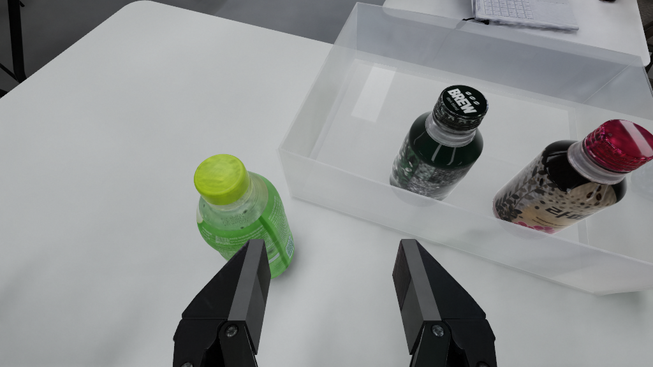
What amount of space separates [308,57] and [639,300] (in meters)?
0.49

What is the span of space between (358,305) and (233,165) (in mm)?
185

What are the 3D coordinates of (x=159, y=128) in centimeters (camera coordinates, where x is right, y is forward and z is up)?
(-22.5, 38.3, 7.4)

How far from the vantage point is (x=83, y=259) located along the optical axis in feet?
0.97

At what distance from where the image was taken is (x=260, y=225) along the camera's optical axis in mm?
190

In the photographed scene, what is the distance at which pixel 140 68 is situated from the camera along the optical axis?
1.458 feet

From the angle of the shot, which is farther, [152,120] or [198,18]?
[198,18]

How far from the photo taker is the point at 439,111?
222 mm

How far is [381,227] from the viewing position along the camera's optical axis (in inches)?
12.31

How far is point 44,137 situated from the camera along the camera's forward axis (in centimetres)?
37.5

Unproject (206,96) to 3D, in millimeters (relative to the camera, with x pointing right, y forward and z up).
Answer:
(-173, 414, 126)

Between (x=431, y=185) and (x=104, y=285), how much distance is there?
13.01 inches

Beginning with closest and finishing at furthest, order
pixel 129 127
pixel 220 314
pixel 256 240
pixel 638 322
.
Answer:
pixel 220 314, pixel 256 240, pixel 638 322, pixel 129 127

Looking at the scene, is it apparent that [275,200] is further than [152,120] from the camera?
No

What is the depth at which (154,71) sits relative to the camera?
0.44 m

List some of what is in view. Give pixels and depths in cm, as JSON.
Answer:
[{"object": "bottle", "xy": [532, 199], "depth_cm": 25.5}]

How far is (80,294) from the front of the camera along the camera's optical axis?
0.911 feet

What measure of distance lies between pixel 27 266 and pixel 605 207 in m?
0.53
